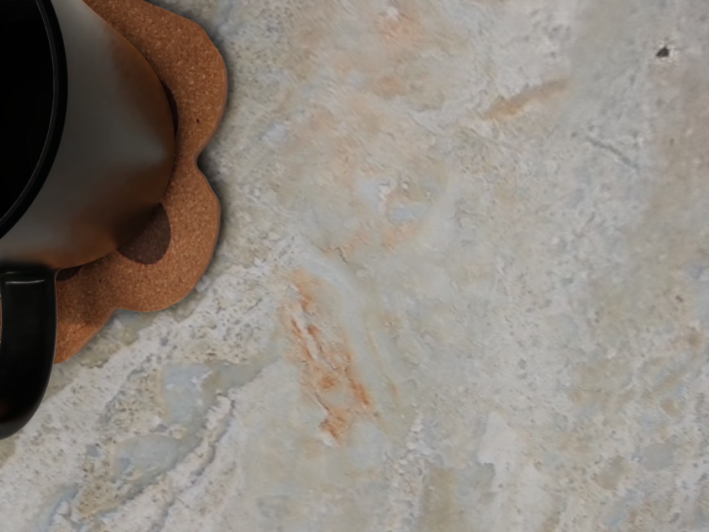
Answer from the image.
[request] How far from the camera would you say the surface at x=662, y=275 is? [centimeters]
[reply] 26.0 cm
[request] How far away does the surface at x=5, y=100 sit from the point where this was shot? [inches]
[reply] 9.6 in
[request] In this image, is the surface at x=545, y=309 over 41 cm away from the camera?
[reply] no
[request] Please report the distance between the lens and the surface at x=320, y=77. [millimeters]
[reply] 258 mm
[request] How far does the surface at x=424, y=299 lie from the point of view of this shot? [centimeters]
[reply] 26.0 cm
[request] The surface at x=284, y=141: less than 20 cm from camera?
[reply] no
